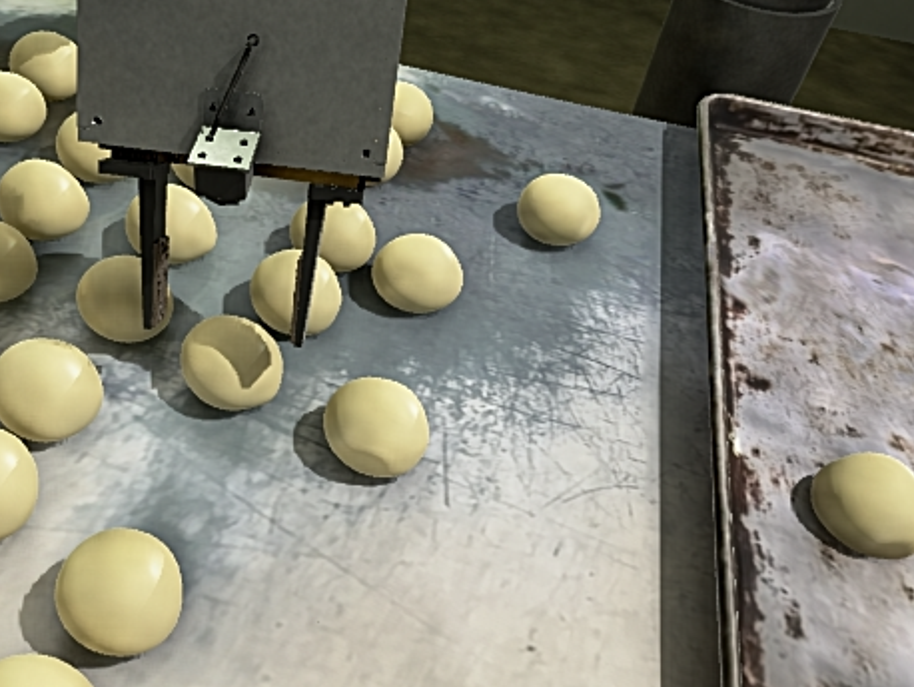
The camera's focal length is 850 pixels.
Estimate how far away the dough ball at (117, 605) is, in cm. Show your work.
Real size: about 5.8 cm
Edges: (117, 527), (117, 654)
Apparent size = 654 - 527 = 127 px
Depth = focal length * real size / apparent size = 850 * 5.8 / 127 = 38.8 cm
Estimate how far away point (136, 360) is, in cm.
51.1
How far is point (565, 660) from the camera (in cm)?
41.0
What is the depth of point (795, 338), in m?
0.558
